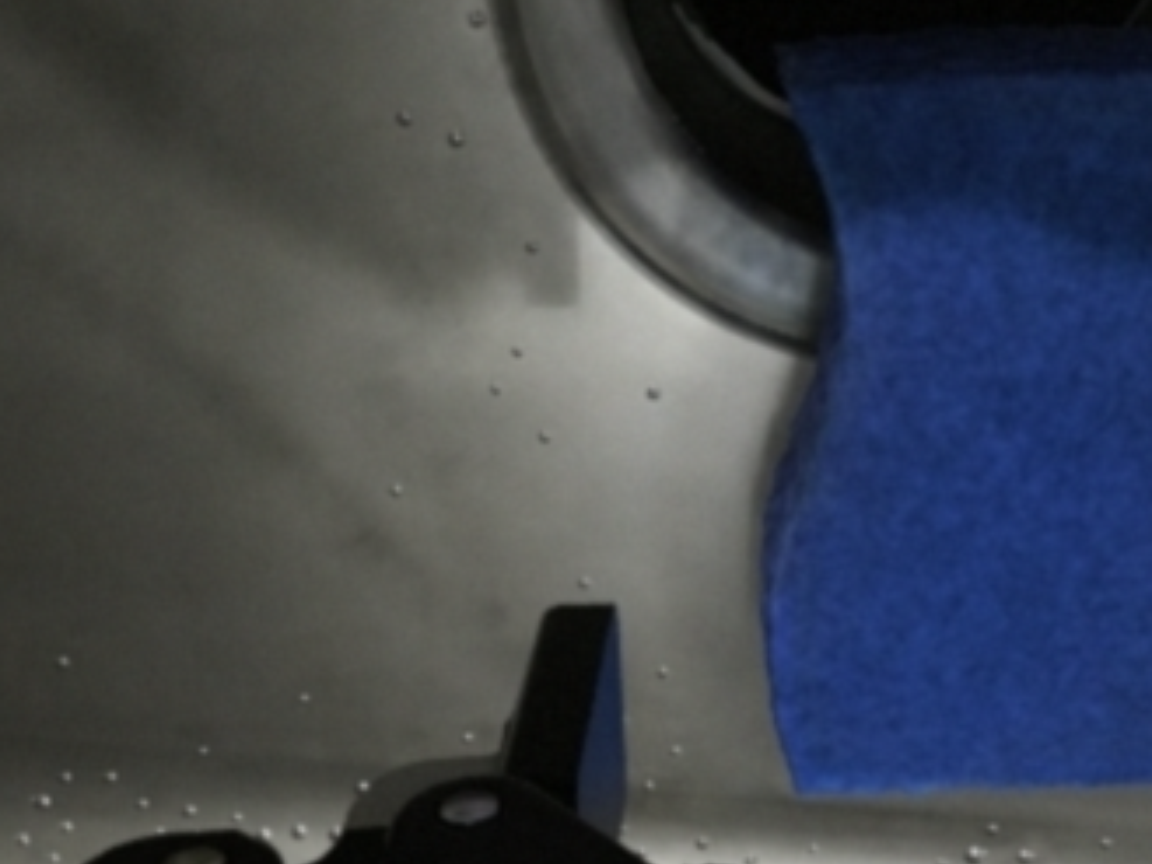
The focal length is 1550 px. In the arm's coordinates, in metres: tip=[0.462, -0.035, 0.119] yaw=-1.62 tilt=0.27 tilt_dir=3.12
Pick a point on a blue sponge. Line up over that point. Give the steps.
Blue sponge: at (933, 515)
Where the gripper would land: (968, 400)
Gap right in the picture ≈ -0.004 m
Gap up in the picture ≈ -0.018 m
Picture right, in the arm's axes = (cos(yaw), sin(yaw)) = (cos(-1.62), sin(-1.62)) = (-0.049, -0.999)
Picture up, in the arm's axes = (-sin(yaw), cos(yaw)) = (0.999, -0.049)
Move = gap right × picture right + gap up × picture up = -0.004 × (-0.049, -0.999) + (-0.018) × (0.999, -0.049) = (-0.018, 0.005) m
Goal = tip + move = (0.462, -0.035) + (-0.018, 0.005) = (0.444, -0.030) m
Length of the move = √((-0.018)² + 0.005²) = 0.019 m
Lined up before moving (within 0.02 m)? 0.019 < 0.02, so yes
